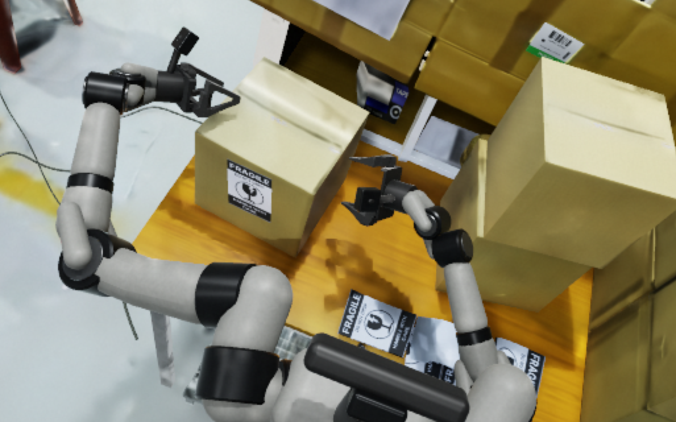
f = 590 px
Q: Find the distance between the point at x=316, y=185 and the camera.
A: 1120 mm
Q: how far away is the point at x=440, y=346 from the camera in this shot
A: 1250 mm
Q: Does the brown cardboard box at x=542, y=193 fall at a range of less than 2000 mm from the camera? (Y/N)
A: Y
